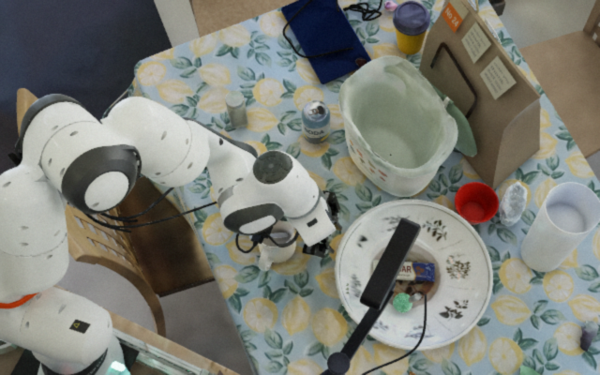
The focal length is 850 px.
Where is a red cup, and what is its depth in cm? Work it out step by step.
Position in the image: (476, 195)
Endpoints: (461, 187), (492, 218)
Span in pixels = sqrt((492 - 461)^2 + (218 - 187)^2) = 44 px
Real span: about 9.6 cm
Depth = focal length * real span / span in pixels = 850 * 9.6 / 44 = 185.5 cm
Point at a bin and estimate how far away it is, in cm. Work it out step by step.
Position in the image: (411, 105)
Endpoints: (360, 146), (435, 91)
Span in pixels = sqrt((435 - 360)^2 + (146 - 91)^2) = 93 px
Real span: about 19.4 cm
Depth = focal length * real span / span in pixels = 850 * 19.4 / 93 = 177.3 cm
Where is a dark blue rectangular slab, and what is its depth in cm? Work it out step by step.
Position in the image: (313, 33)
Endpoints: (303, 52), (351, 26)
Span in pixels = sqrt((351 - 303)^2 + (52 - 26)^2) = 55 px
Real span: about 13.9 cm
Depth = focal length * real span / span in pixels = 850 * 13.9 / 55 = 214.8 cm
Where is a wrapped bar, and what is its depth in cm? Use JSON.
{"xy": [427, 275], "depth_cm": 182.9}
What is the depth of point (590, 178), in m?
1.93
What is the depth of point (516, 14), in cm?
302.2
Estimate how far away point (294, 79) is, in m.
2.07
